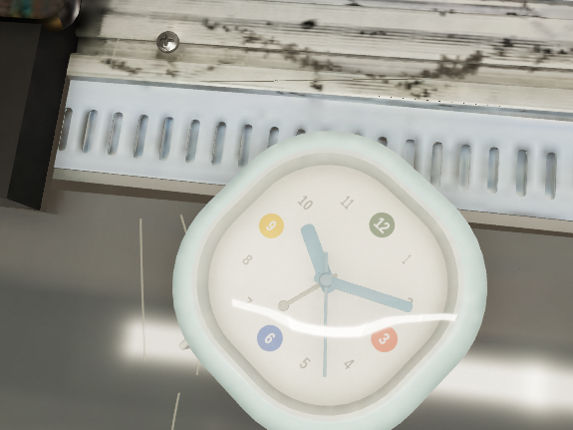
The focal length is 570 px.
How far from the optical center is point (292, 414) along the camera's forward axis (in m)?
0.170

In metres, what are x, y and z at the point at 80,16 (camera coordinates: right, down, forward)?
(-0.088, -0.085, 0.248)

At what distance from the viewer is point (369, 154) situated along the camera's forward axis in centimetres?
18.2

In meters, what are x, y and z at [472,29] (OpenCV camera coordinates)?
(0.075, -0.075, 0.229)

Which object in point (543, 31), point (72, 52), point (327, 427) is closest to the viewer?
point (327, 427)

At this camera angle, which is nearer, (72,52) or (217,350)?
(217,350)

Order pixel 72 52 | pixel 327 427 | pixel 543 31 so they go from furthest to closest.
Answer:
pixel 72 52
pixel 543 31
pixel 327 427

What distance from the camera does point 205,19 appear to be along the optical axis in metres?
0.242

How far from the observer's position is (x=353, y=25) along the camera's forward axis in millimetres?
235

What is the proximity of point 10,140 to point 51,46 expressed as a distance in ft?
0.140

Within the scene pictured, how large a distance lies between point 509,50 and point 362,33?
59mm

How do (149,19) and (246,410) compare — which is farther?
(149,19)

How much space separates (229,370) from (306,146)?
0.074 meters

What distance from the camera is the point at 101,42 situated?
0.253m

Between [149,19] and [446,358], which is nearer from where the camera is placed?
[446,358]

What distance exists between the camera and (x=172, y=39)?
23.8cm

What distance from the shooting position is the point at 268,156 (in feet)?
0.612

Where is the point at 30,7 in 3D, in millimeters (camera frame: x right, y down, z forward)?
(-96, -78, 219)

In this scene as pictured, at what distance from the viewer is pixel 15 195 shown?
216mm

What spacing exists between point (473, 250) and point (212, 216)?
0.272ft

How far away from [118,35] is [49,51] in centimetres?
3.0

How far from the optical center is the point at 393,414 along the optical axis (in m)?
0.169

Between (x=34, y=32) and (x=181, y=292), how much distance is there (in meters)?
0.120
